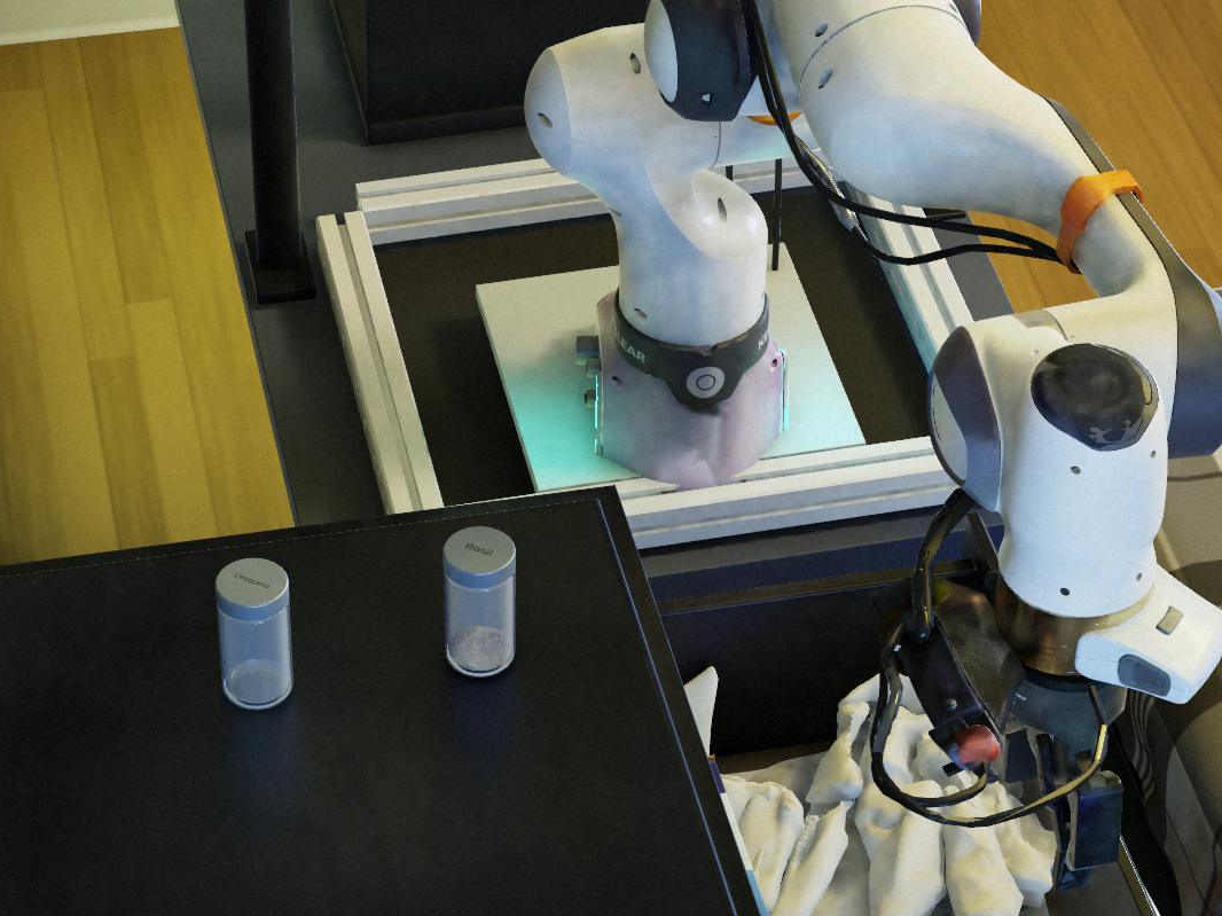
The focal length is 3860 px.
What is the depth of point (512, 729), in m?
2.375
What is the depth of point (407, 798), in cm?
233.0
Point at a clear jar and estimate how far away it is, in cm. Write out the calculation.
Pixel: (249, 674)
Edges: (220, 657), (292, 654)
Span in pixels = √((292 - 220)² + (657 - 654)²) = 72 px
Actual span ≈ 4.4 cm
Depth = focal length · actual span / span in pixels = 3860 · 4.4 / 72 = 235.9 cm
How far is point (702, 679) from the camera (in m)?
2.549
